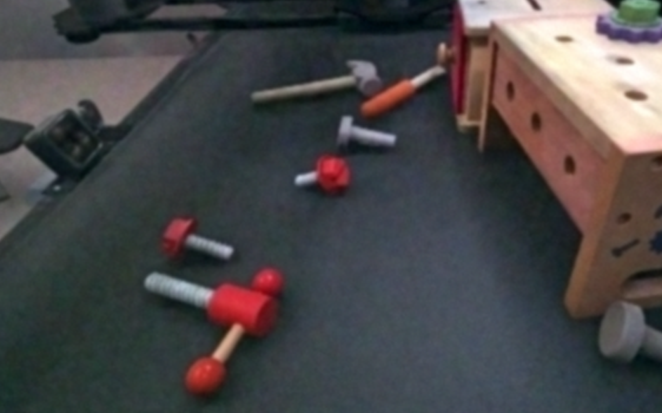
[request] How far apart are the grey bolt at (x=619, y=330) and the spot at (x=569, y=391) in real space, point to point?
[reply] ~4.4 centimetres
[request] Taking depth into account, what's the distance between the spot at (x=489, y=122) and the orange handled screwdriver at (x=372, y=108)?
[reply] Straight line: 13.5 centimetres.
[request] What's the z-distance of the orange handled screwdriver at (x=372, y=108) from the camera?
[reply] 47.7 centimetres from the camera.
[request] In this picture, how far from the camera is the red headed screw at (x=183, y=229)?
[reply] Somewhere near 33.5 centimetres.
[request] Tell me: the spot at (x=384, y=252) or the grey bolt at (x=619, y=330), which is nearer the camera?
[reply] The grey bolt at (x=619, y=330), I think.
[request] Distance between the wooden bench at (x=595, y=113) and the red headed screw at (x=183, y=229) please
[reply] Roughly 28.0 centimetres.
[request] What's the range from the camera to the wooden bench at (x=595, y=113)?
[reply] It's 21.6 centimetres away.
